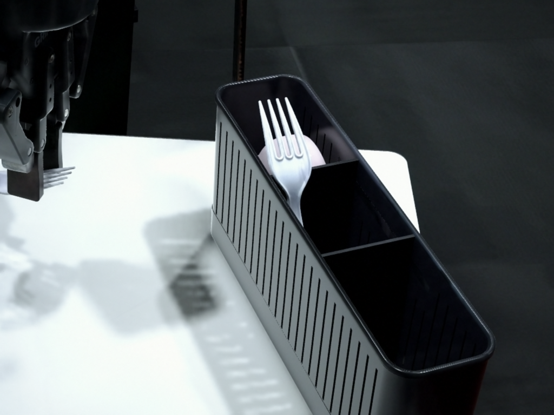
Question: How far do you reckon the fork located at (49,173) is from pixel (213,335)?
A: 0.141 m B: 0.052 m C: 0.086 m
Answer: A: 0.141 m

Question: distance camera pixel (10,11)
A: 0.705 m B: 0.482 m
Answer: A: 0.705 m

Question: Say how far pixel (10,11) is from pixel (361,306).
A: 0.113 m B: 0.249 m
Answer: B: 0.249 m

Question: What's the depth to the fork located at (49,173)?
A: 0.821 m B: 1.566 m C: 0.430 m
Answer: A: 0.821 m

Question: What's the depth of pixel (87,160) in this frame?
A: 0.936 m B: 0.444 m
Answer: A: 0.936 m

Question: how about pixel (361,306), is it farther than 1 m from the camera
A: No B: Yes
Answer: A: No

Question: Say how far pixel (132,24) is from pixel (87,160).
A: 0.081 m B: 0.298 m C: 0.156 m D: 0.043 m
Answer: B: 0.298 m

